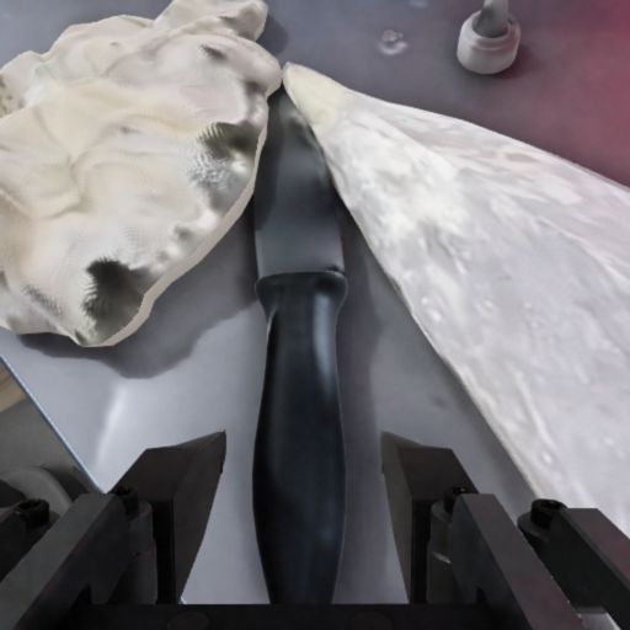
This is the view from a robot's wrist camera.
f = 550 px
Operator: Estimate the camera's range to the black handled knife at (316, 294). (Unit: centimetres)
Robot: Approximately 17.6 cm.
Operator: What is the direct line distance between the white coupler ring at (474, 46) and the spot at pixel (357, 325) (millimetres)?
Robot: Approximately 135 mm.
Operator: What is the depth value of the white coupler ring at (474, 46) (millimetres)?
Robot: Approximately 235 mm.
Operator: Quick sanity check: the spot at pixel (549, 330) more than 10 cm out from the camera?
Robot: Yes.
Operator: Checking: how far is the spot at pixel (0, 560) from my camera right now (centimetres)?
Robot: Approximately 7.1 cm.
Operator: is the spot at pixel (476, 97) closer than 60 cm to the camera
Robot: Yes.
